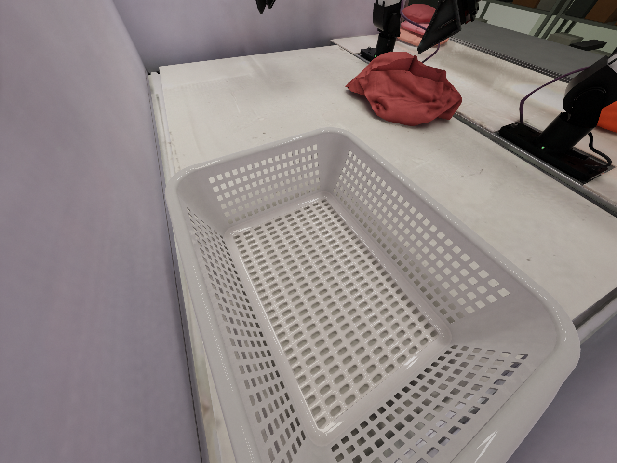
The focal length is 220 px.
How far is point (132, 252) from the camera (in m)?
0.22
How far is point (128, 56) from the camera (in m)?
0.55
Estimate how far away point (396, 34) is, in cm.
71.5
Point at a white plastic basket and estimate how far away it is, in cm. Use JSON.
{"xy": [518, 324], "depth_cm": 19.4}
